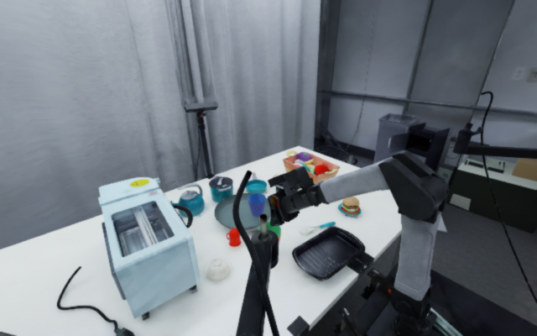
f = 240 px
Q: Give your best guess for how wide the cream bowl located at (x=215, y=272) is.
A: It's about 7.8 cm across.
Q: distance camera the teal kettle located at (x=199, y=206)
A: 102.8 cm from the camera.
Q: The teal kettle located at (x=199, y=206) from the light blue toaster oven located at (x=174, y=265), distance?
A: approx 41.8 cm
